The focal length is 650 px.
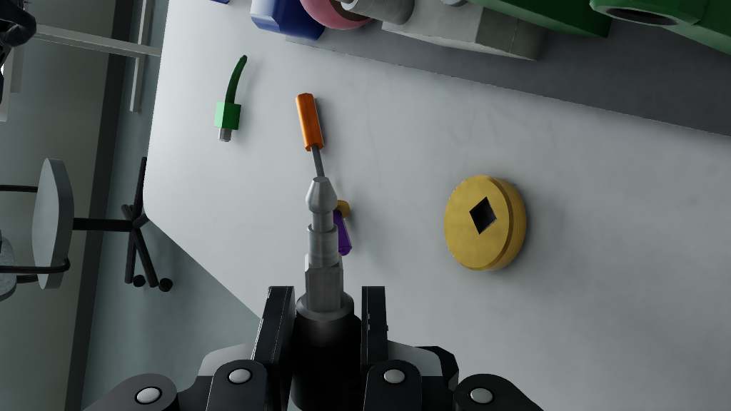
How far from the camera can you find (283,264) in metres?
0.51

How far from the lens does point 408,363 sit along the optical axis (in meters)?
0.15

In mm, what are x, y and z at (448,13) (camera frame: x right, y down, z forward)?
(37, -86, 292)

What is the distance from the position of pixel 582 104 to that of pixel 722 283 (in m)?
0.09

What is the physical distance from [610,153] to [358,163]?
18.8cm

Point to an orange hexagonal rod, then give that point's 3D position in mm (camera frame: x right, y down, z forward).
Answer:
(313, 129), at (-37, -54, 464)

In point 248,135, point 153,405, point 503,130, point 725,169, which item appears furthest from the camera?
point 248,135

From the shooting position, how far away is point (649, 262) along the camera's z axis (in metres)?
0.26

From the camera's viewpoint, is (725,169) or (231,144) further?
(231,144)

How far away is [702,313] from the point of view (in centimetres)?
24.6

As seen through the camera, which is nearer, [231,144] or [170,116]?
[231,144]

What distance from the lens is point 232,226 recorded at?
586 mm

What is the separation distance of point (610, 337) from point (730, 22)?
143 millimetres

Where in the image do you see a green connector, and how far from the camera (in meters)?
(225, 110), 0.576 meters

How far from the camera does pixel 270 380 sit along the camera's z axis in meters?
0.15

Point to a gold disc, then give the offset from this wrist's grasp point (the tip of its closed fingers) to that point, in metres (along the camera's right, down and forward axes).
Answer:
(467, 213), offset (0.063, -0.027, 0.141)

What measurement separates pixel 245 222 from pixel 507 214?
0.31 m

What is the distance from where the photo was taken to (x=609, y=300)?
0.909 feet

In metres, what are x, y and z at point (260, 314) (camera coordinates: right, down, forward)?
(-0.085, 0.089, 0.532)

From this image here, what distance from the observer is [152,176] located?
0.77 meters
